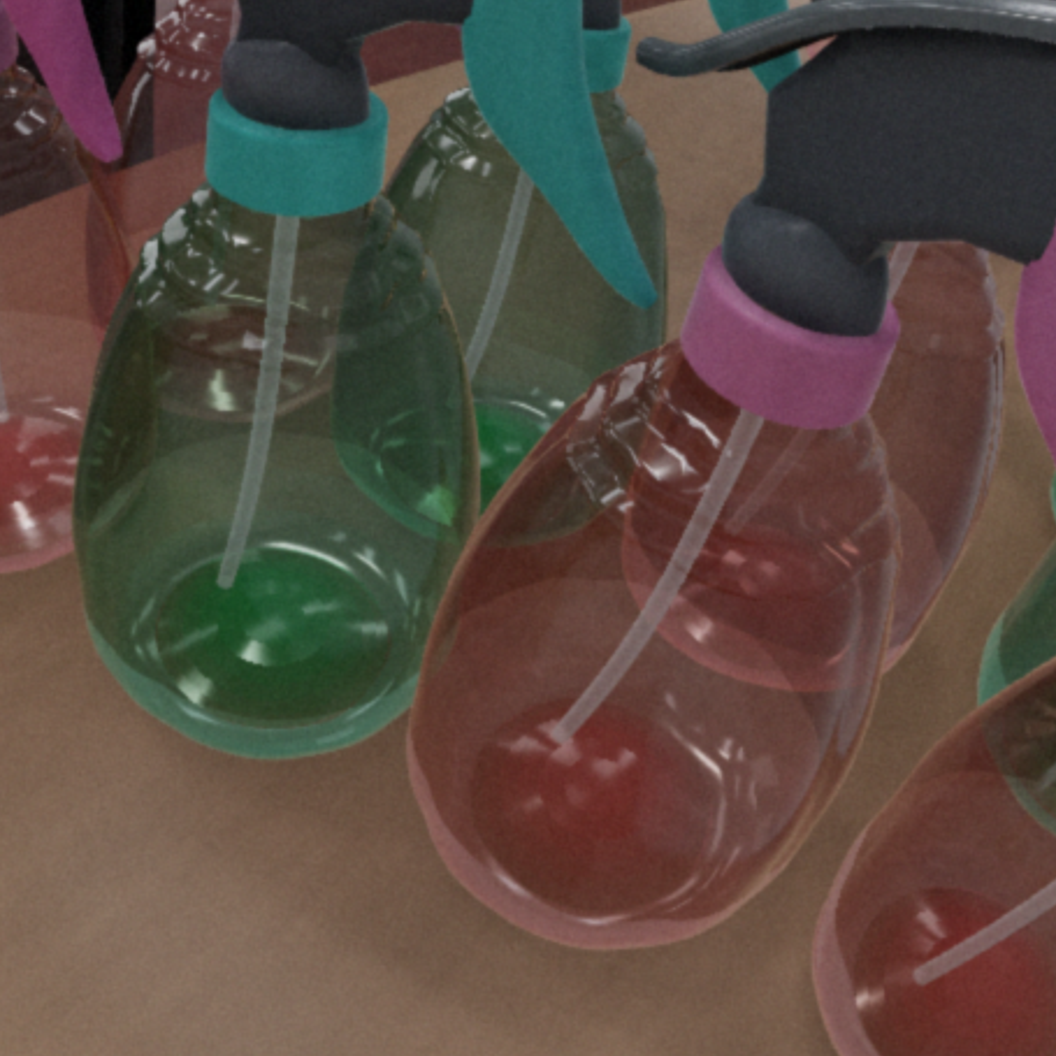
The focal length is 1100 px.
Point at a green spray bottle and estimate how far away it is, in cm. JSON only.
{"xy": [221, 395], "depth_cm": 17.6}
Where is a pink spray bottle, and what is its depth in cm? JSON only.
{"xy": [637, 743], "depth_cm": 16.0}
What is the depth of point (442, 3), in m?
0.146
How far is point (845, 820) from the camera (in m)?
0.238
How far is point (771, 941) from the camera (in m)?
0.213
